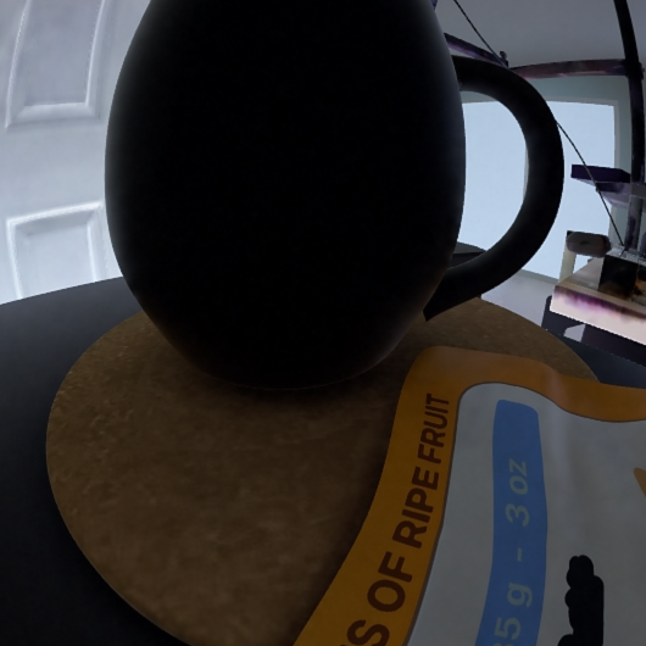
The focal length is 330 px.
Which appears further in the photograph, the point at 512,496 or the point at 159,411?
the point at 159,411

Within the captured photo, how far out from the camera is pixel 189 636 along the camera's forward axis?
27mm

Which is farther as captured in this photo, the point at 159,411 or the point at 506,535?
the point at 159,411

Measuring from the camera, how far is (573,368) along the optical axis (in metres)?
0.088

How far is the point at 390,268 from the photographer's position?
0.189 ft

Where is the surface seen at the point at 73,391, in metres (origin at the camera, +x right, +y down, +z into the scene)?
(-0.071, 0.021, 0.074)

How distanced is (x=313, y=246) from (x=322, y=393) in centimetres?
4.4

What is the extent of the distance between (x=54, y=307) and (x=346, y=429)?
0.664ft

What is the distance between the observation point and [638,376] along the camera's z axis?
0.309 ft

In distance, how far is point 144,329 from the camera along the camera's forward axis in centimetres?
11.4

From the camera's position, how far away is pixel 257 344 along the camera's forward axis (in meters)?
0.063

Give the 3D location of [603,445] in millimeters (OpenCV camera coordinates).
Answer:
(58, 27, 48)

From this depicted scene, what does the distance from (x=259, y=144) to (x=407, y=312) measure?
4.7 centimetres

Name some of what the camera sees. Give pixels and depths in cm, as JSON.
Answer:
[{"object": "black mug", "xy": [241, 137], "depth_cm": 4.2}]

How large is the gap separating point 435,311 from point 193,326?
0.064 meters

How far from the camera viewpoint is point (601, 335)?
0.242m

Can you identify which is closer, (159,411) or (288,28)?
(288,28)

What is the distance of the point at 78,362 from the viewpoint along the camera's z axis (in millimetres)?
88
